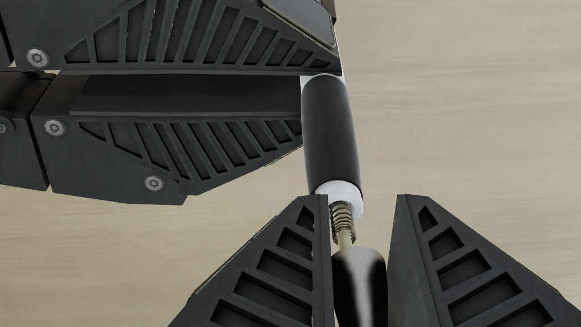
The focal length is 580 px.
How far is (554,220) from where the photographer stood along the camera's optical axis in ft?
1.087

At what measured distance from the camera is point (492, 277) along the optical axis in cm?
6.9

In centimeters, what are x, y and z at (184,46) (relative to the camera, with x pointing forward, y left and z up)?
(12.9, 2.4, 2.6)

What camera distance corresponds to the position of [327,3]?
16.1cm

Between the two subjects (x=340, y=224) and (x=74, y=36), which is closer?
(x=340, y=224)

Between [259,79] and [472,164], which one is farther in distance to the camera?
[472,164]

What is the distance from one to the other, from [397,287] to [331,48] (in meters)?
0.067

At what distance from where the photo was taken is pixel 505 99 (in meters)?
0.284

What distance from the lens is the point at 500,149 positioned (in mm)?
302

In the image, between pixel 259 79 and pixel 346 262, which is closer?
pixel 346 262

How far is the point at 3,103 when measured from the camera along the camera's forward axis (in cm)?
14.4

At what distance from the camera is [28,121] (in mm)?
141

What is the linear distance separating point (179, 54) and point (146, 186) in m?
0.040

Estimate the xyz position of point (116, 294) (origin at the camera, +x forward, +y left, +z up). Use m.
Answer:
(0.363, 0.109, -0.082)

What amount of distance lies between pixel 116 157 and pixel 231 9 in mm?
49

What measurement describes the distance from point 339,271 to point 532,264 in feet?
1.000

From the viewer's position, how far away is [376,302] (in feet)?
0.265
